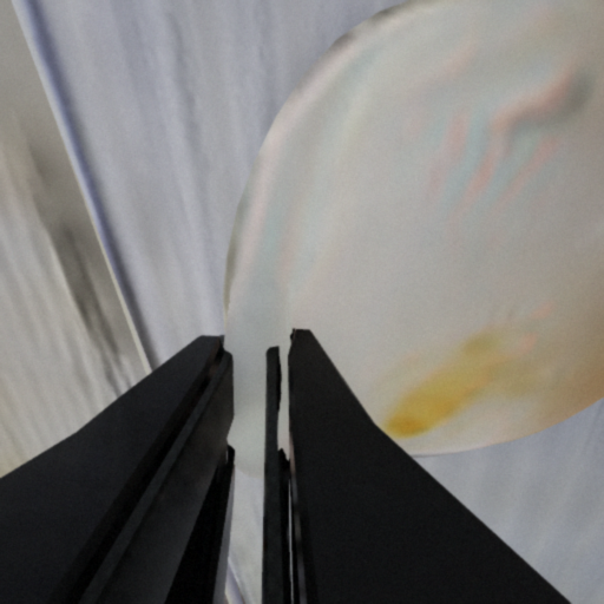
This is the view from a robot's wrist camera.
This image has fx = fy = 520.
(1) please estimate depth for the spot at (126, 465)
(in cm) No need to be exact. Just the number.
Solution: 4
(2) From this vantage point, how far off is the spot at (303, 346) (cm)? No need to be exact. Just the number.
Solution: 7
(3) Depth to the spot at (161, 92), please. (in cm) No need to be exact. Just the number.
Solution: 10
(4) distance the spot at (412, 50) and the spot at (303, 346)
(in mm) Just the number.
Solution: 47
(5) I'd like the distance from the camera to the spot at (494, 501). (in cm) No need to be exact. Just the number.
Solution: 16
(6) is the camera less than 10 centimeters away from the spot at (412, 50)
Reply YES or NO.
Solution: YES.
